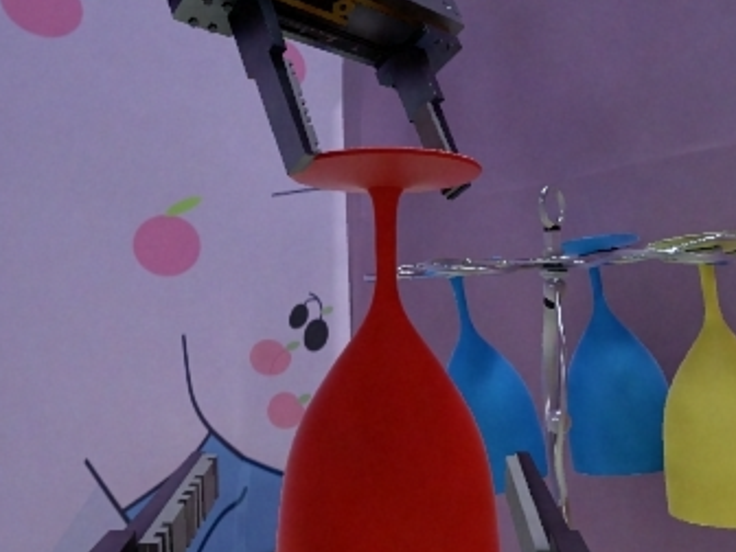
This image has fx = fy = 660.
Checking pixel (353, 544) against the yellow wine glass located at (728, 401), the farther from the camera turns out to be the yellow wine glass located at (728, 401).
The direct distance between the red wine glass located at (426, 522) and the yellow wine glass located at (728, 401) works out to 25 centimetres.
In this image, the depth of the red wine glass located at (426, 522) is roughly 21 centimetres.
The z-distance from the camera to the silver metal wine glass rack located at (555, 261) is 40 centimetres.
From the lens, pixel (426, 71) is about 29 centimetres away.
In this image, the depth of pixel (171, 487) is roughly 17 centimetres.
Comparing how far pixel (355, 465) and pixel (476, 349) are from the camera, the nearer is pixel (355, 465).
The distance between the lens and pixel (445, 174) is 24 centimetres.
